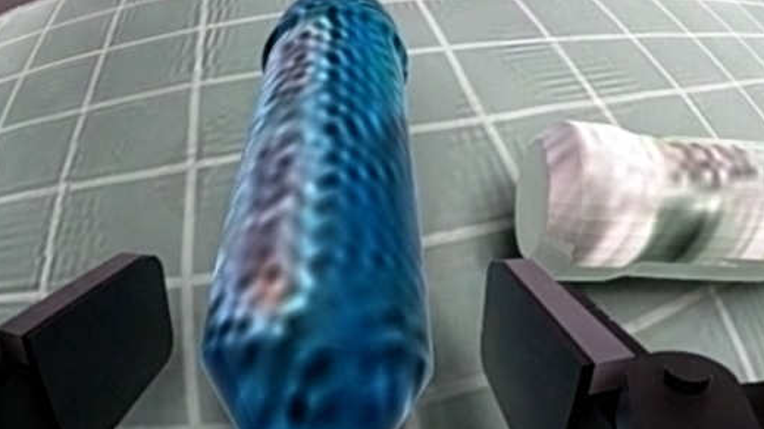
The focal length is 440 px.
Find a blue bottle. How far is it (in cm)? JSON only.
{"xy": [300, 293], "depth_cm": 6.0}
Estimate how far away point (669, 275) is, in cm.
8.8
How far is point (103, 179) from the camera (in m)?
0.126
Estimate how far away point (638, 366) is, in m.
0.034
